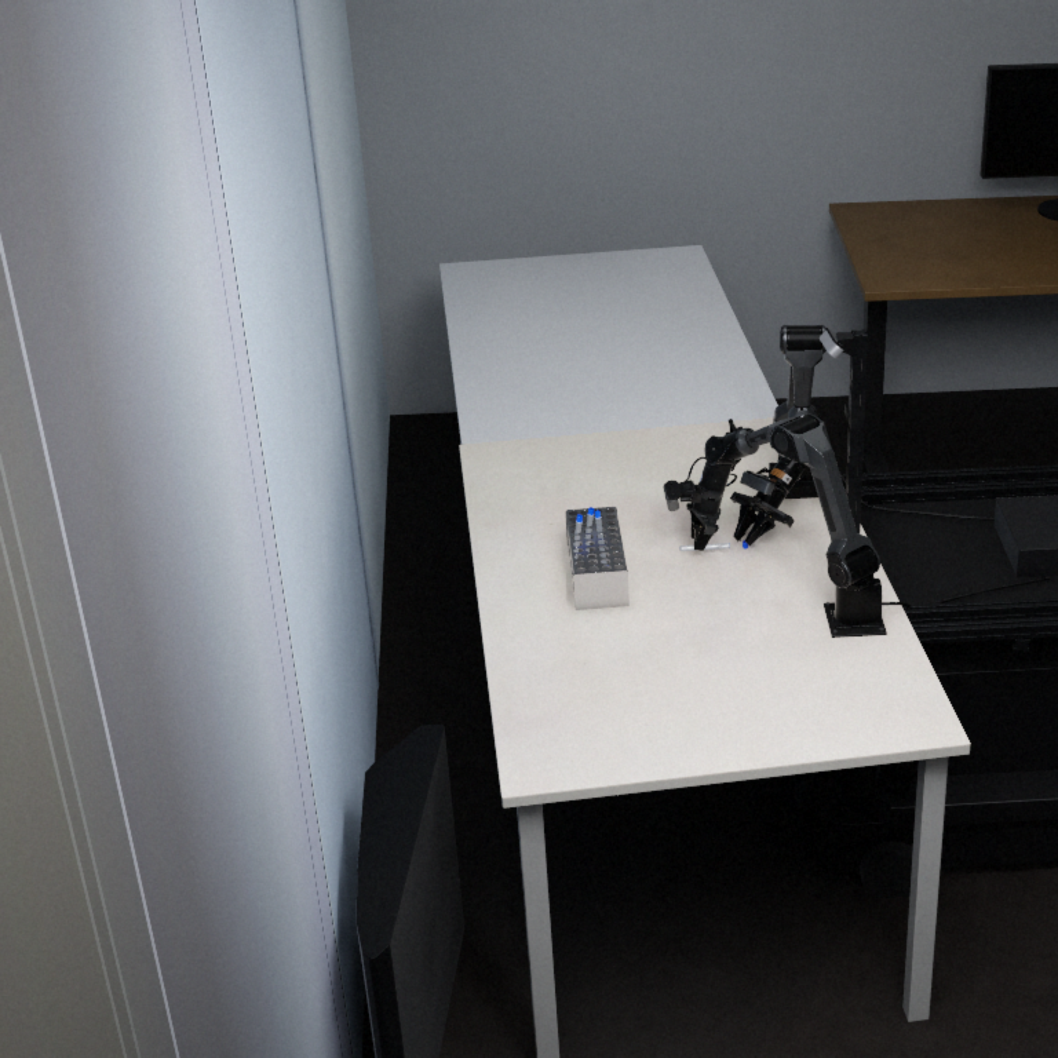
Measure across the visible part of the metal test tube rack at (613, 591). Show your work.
Actual size: about 11.1 cm
Edge pixels: (570, 561), (623, 555)
Size in the image = sqrt((623 - 570)^2 + (561 - 555)^2) = 53 px
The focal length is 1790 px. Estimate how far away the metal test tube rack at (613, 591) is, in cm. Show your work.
Distance from the camera = focal length * actual size / size in the image = 1790 * 11.1 / 53 = 374.9 cm
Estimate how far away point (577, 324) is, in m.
4.97
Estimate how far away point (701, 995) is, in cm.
374.1
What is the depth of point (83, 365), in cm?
204.3
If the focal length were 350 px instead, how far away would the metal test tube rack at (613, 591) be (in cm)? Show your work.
Distance from the camera = focal length * actual size / size in the image = 350 * 11.1 / 53 = 73.3 cm
